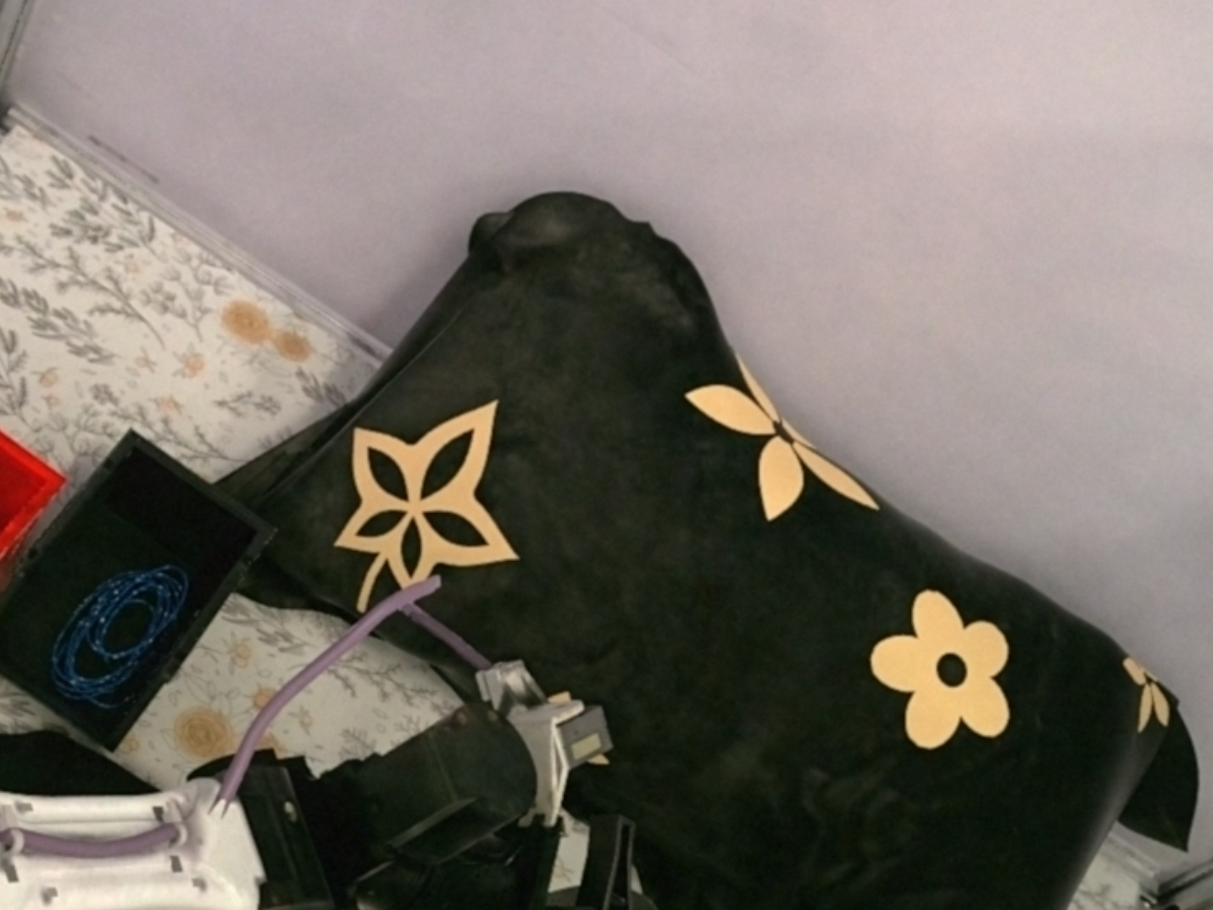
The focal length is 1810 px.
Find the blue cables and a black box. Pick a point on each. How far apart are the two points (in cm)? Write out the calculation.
Blue cables: pixel (135, 652), depth ≈ 118.9 cm
Black box: pixel (117, 503), depth ≈ 125.3 cm
Difference across the image ≈ 9.6 cm
Depth difference = 125.3 - 118.9 = 6.4 cm
Total distance = sqrt(difference across the image^2 + depth difference^2) = sqrt(9.6^2 + 6.4^2) = 11.5 cm
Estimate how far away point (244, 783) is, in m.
0.791
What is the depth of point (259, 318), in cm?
142.3
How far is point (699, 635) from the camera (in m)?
1.193
